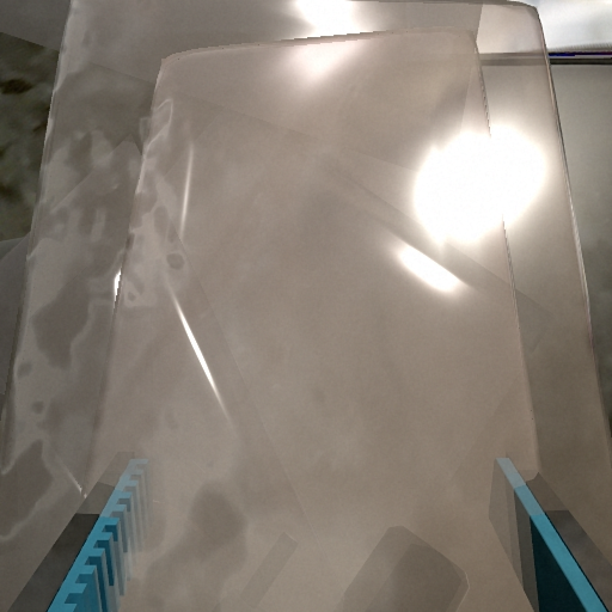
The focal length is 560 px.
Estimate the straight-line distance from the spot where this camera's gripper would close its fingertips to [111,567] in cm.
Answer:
4.6

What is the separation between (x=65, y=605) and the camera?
3.32 inches

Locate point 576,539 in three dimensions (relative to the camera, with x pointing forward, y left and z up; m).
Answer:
(0.098, -0.047, -0.040)

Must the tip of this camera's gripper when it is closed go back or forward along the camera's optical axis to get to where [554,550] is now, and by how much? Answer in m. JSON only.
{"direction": "back", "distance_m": 0.031}

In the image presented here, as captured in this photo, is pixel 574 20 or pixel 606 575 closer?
pixel 606 575

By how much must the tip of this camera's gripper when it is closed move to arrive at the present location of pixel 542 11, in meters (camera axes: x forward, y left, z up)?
(0.080, -0.083, 0.149)

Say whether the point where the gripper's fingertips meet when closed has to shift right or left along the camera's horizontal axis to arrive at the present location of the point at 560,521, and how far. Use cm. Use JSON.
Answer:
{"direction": "right", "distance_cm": 4.3}

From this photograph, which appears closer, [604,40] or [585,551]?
[585,551]

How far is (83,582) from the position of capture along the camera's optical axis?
9.0 cm

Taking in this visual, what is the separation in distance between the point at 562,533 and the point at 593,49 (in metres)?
0.180

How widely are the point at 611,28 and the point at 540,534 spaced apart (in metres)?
0.189

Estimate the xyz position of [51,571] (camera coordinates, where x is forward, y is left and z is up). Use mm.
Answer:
(90, 41, -43)

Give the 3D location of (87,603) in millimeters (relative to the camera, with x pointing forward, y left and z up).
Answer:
(89, 34, -47)

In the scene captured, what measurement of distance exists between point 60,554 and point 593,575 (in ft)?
0.285

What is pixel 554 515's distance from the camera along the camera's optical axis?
0.104 metres

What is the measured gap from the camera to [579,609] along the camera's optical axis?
0.086 metres

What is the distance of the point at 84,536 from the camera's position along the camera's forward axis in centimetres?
9.8

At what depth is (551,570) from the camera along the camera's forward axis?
95 millimetres

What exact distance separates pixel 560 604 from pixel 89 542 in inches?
3.14

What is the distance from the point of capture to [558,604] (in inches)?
3.64

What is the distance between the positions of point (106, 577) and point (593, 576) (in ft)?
0.264

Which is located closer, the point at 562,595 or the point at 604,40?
the point at 562,595

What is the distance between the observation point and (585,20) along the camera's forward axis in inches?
8.06

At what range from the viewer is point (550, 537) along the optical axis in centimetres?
9.9
